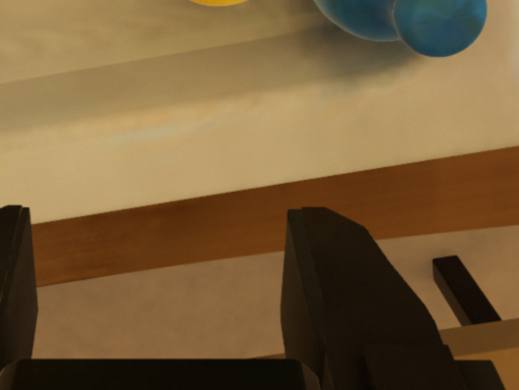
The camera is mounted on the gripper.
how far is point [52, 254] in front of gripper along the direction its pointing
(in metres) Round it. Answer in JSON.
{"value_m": 0.16}

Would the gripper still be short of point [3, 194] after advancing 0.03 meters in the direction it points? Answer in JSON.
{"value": true}

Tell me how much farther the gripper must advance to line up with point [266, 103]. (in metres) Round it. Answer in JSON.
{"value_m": 0.08}

